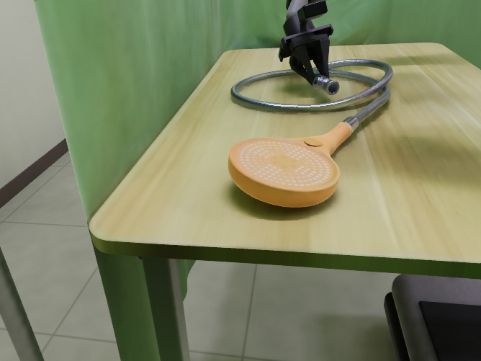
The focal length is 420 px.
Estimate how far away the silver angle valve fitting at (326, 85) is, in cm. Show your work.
True span ≈ 5.0 cm
Edges: (313, 80), (338, 90)
Span in pixels = √((338 − 313)² + (90 − 80)²) = 27 px
Depth = focal length × true span ÷ span in pixels = 420 × 5.0 ÷ 27 = 77.8 cm
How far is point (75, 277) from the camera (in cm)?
155.1
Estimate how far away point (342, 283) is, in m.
1.422
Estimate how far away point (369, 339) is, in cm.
121.0
